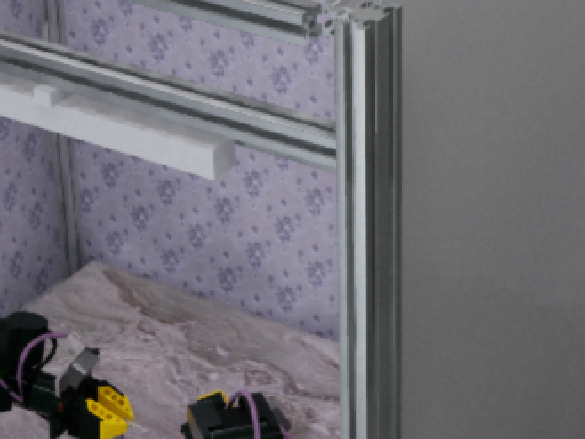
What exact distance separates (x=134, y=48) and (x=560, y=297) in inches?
50.11

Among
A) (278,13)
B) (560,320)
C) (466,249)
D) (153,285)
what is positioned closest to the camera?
(278,13)

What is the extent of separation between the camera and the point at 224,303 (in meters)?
3.524

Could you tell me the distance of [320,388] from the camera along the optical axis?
3.278 metres

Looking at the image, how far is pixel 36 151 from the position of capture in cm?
352.4

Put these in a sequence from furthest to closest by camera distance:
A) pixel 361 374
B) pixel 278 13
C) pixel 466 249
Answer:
pixel 466 249, pixel 361 374, pixel 278 13

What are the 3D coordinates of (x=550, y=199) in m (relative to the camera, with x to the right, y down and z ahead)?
(0.265, -0.020, 2.200)

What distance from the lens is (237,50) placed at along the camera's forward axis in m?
3.269

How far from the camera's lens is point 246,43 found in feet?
10.673

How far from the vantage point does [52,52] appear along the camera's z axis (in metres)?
2.009

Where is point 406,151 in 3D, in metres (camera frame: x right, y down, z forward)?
(0.101, -0.060, 1.901)

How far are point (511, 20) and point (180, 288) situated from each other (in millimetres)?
1634

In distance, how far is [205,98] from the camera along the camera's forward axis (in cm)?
190.3

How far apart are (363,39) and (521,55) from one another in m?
0.352

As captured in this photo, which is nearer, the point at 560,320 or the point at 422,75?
the point at 422,75

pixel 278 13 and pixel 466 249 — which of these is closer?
pixel 278 13

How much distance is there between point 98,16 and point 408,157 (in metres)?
1.576

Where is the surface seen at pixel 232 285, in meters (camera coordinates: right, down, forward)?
(-0.099, 0.108, 3.496)

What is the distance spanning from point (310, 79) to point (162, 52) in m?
0.278

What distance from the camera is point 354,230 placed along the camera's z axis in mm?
1847

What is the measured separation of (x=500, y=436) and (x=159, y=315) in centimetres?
129.7

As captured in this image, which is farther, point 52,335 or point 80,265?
point 80,265

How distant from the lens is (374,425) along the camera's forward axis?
6.409 feet
